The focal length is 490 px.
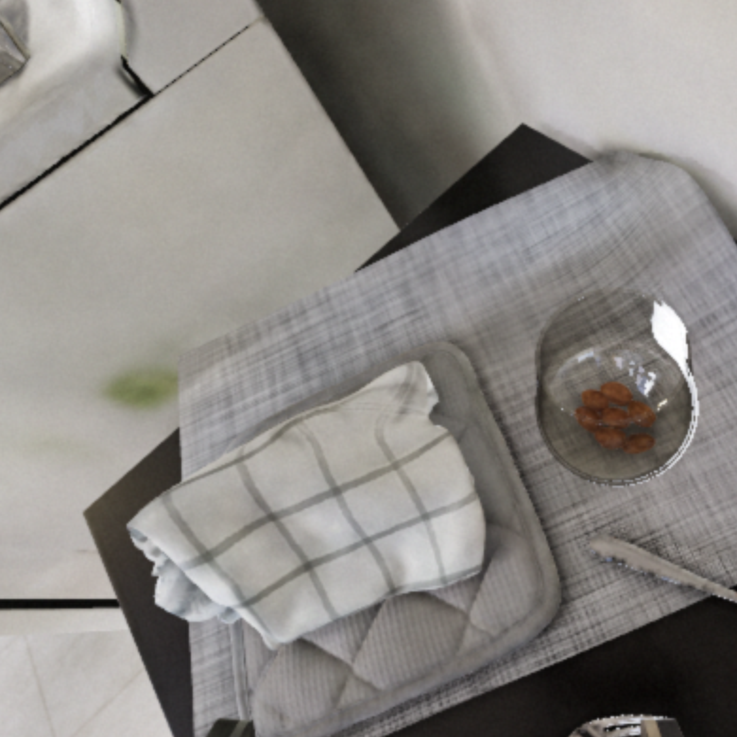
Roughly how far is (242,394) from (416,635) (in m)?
0.242

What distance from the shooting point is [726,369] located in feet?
0.868

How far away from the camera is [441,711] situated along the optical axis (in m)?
0.277

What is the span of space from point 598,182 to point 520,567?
30.3cm

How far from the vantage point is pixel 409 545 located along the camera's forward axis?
0.956ft

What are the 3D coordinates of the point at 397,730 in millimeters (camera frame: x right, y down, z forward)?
(22, 203, 285)

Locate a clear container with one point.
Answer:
(599,335)

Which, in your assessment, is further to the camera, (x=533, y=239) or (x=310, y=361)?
(x=310, y=361)

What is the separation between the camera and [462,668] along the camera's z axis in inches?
10.66

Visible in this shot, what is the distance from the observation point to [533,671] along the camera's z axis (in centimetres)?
25.7

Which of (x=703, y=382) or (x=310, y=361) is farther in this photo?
(x=310, y=361)

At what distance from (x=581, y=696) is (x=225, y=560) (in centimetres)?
20.2

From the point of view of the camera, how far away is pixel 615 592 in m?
0.250

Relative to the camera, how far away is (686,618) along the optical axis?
22.9 centimetres

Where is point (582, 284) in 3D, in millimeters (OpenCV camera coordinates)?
(162, -66, 338)

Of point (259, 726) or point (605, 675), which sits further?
point (259, 726)

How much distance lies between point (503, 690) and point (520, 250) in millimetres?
303

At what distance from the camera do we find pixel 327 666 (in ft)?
1.006

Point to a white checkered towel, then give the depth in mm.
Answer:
(324, 518), 284 mm
